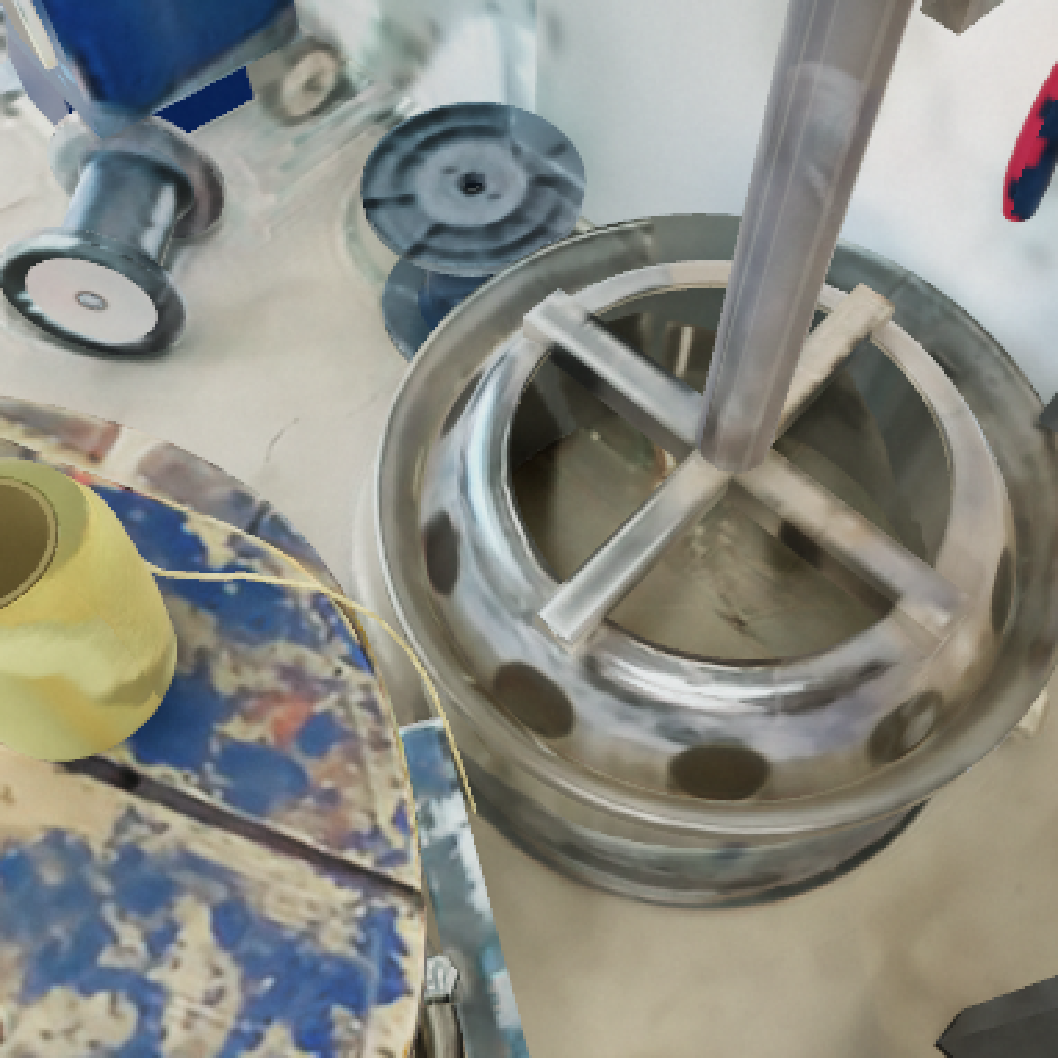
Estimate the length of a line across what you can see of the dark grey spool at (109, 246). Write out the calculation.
True size ≈ 30.3 cm
Opposite edges: (71, 342), (160, 119)
Size in the image = √((160 − 71)² + (342 − 119)²) = 240 px
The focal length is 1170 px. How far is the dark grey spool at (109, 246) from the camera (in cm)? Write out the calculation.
Depth = focal length × true size / size in the image = 1170 × 30.3 / 240 = 147.7 cm
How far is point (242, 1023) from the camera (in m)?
0.379
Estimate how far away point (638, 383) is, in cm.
104.7
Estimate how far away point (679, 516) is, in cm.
97.5
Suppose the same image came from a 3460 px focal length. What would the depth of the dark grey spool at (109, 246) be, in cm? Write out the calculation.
Depth = focal length × true size / size in the image = 3460 × 30.3 / 240 = 436.8 cm
